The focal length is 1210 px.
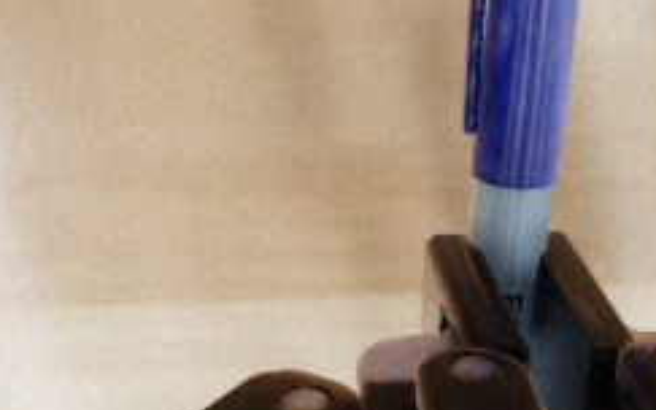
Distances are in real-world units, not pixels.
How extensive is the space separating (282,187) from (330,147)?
1.0 centimetres

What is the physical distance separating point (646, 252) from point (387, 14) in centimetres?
6.0

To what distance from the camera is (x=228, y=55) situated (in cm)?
18.5

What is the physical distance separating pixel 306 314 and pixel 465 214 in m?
0.031

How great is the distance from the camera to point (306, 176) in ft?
0.633

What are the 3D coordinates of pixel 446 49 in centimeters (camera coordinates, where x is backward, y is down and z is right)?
(-18.7, -2.4, 1.8)

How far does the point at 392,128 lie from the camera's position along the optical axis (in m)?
0.191

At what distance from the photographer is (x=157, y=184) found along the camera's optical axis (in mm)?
192

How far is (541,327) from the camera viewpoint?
15.7 centimetres

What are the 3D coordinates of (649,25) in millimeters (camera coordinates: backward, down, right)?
(-188, -27, 49)

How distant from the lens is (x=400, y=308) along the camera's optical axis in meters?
0.202

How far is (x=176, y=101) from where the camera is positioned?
7.37 inches

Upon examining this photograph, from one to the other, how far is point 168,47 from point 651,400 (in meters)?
0.096

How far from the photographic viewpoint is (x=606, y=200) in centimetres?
19.8

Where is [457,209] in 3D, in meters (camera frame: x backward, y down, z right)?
(-0.197, 0.001, 0.021)

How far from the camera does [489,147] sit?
15.2cm
